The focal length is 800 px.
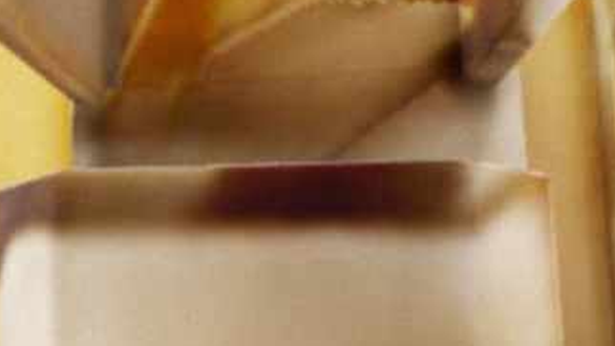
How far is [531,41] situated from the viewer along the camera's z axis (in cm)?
15.2

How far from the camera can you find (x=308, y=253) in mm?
96

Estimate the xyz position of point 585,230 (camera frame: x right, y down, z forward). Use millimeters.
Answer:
(73, 15, 215)

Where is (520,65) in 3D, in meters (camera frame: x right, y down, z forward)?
(0.057, -0.029, 0.223)

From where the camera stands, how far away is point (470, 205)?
0.321ft

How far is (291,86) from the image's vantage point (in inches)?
7.20

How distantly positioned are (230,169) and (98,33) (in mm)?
95

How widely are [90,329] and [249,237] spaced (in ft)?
0.07

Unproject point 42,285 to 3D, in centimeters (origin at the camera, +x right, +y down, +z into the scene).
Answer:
(-3.3, 1.4, 9.7)

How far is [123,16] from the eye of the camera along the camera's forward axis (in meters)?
0.19

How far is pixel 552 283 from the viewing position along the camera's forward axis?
0.11m

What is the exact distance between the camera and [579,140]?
0.22 meters

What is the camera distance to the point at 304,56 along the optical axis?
18.4 centimetres

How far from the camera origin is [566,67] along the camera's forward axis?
0.22 metres
